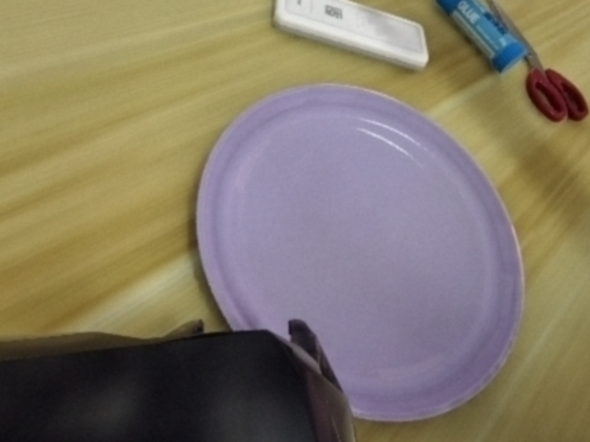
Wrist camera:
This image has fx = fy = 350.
Checking: how far is the purple plate at (444, 271) from my camera right now? Give it in meters. A rough figure will do. Leave out the unit. Answer: 0.22
How much distance separates the camera from the red-handled scissors at (555, 94)? Give it in meters. A rough figure will do. Leave out the unit. Answer: 0.33
How far is pixel (343, 253) from me, looking through this camera? Give it in meters. A rough figure will do. Leave out the unit. Answer: 0.20
